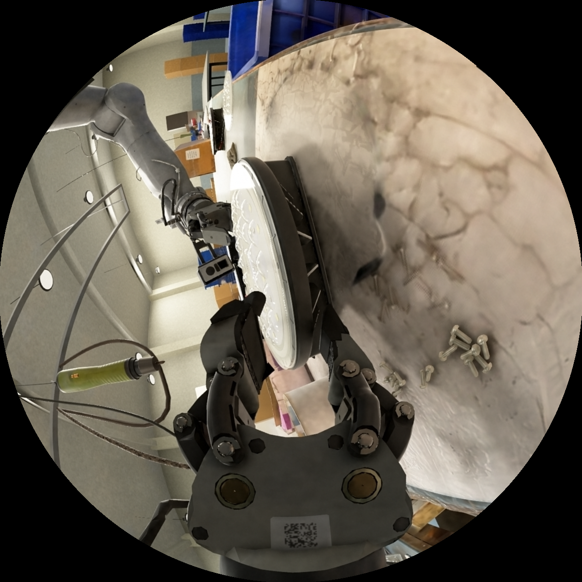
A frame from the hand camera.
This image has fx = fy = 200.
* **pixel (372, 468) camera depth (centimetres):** 4.2
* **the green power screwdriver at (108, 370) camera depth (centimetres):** 20.2
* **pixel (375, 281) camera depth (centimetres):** 10.5
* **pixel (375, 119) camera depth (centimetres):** 6.3
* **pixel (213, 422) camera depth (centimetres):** 5.2
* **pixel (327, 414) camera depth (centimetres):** 14.5
